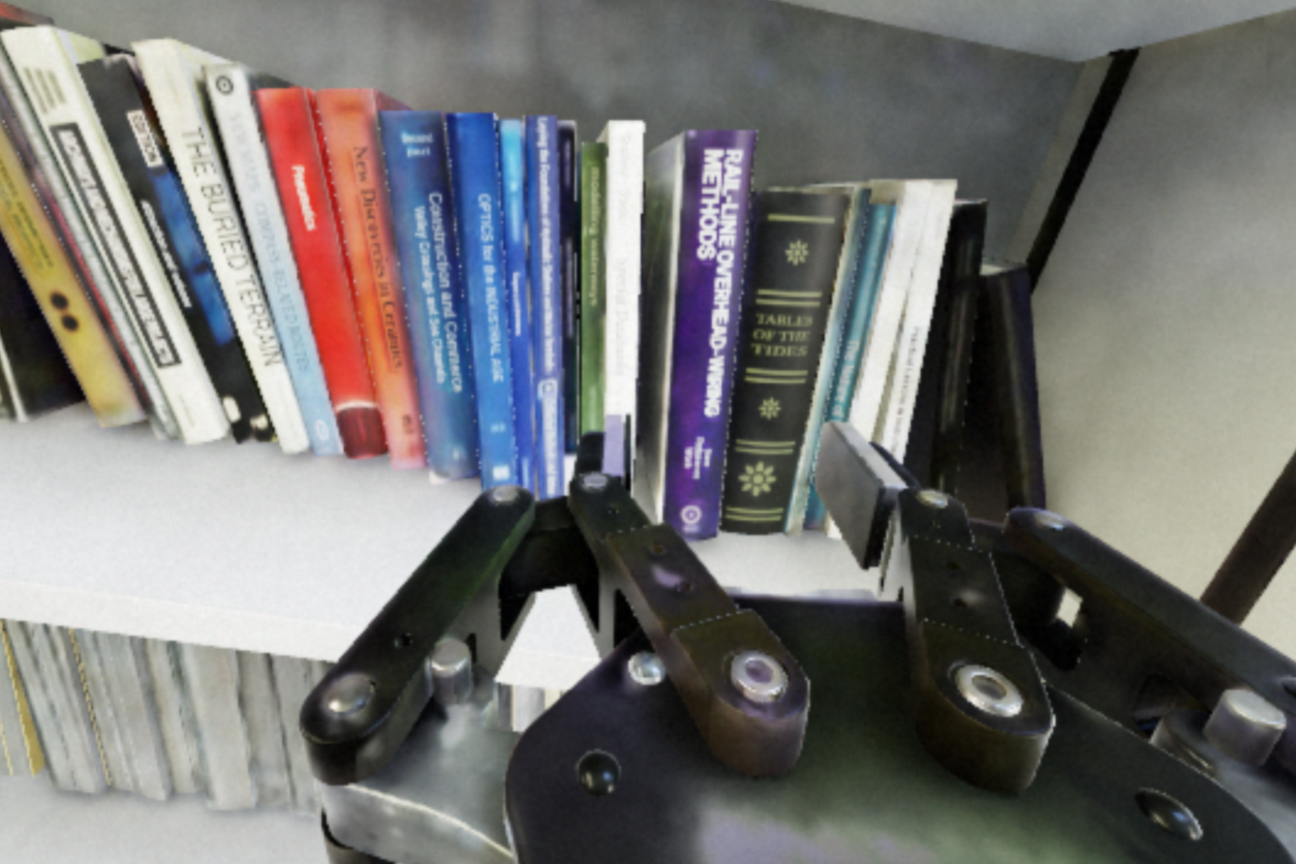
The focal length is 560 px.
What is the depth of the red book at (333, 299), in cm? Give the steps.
True span ≈ 22.5 cm
Opposite edges: (281, 88), (373, 456)
Span in the image = √((373 − 281)² + (456 − 88)²) = 379 px
Depth = focal length × true span / span in the image = 560 × 22.5 / 379 = 33.2 cm
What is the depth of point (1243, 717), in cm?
7.1
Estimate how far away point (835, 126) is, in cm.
47.2
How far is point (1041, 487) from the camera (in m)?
0.392
